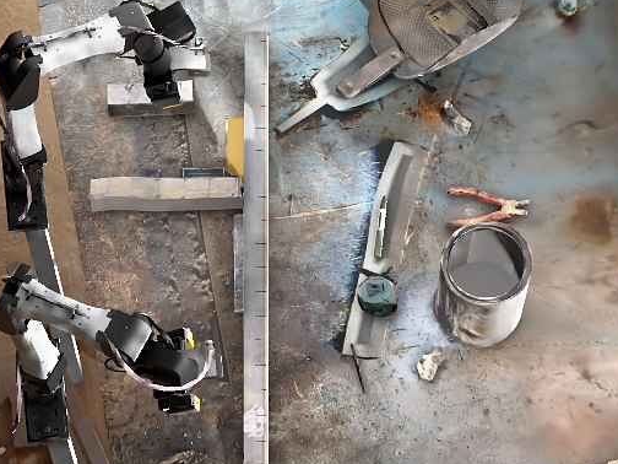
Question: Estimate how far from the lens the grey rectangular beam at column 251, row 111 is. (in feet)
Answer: 15.1 ft

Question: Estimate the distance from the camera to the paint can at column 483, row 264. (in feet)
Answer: 14.7 ft

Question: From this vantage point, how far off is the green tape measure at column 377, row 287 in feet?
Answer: 14.6 ft

